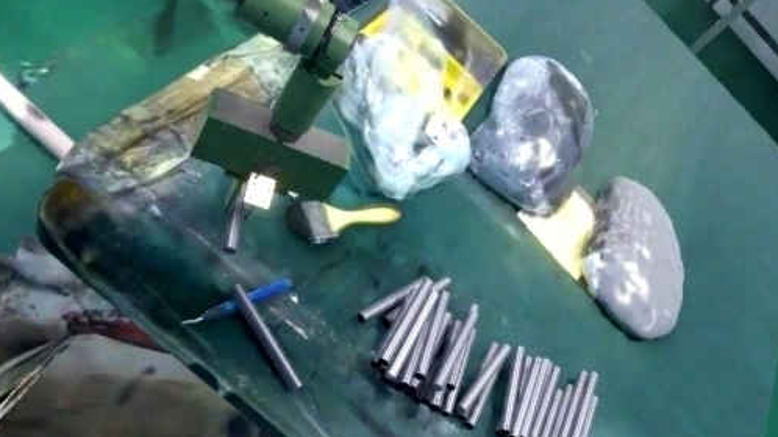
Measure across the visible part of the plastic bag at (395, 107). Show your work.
Actual size ≈ 25.8 cm
Opposite edges: (376, 33), (418, 191)
Apparent size = sqrt((418 - 376)^2 + (191 - 33)^2) = 163 px
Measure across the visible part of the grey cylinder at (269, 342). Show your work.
Actual size ≈ 14.1 cm
Opposite edges: (234, 285), (298, 388)
Apparent size = sqrt((298 - 234)^2 + (388 - 285)^2) = 121 px
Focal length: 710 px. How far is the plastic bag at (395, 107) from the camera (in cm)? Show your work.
Depth = focal length * actual size / apparent size = 710 * 25.8 / 163 = 112.4 cm
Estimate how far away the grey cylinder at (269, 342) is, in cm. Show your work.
Depth = focal length * actual size / apparent size = 710 * 14.1 / 121 = 82.7 cm
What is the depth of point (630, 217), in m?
1.306
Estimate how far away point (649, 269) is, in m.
1.258
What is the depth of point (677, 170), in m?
1.621
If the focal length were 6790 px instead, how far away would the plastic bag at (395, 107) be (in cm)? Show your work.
Depth = focal length * actual size / apparent size = 6790 * 25.8 / 163 = 1074.7 cm
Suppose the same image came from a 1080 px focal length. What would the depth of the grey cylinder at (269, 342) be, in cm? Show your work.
Depth = focal length * actual size / apparent size = 1080 * 14.1 / 121 = 125.9 cm
